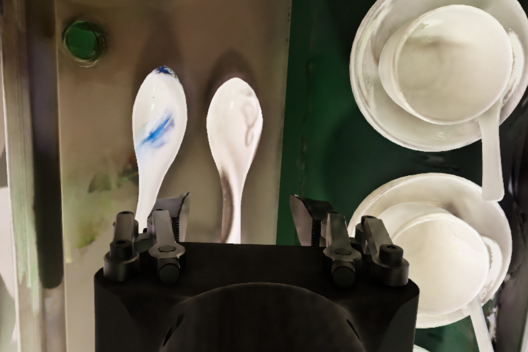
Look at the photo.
### From this photo, how wide is the green disc near <92, 47>?
A: 2.0 cm B: 3.0 cm C: 0.9 cm D: 1.3 cm
B

### Checking: how far is the cup near <450, 77> from my camera right now?
A: 29.6 cm B: 18.3 cm C: 47.9 cm
A

### How much distance separates the camera from the spoon near <495, 190>?
A: 16.8 cm B: 37.1 cm C: 25.0 cm
C

